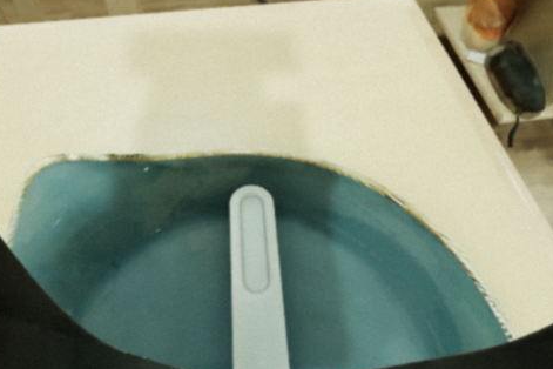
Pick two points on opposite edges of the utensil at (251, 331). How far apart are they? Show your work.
True span ~ 1.9 cm
Edges: (232, 332), (286, 331)
Apparent span = sqrt((286 - 232)**2 + (332 - 331)**2) = 54 px
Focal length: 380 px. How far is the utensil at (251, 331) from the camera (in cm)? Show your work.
Depth = focal length * true span / apparent span = 380 * 1.9 / 54 = 13.4 cm
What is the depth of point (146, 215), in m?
0.161
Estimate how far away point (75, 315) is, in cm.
14.8
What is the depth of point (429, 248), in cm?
14.9
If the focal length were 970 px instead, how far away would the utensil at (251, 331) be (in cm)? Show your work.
Depth = focal length * true span / apparent span = 970 * 1.9 / 54 = 34.1 cm
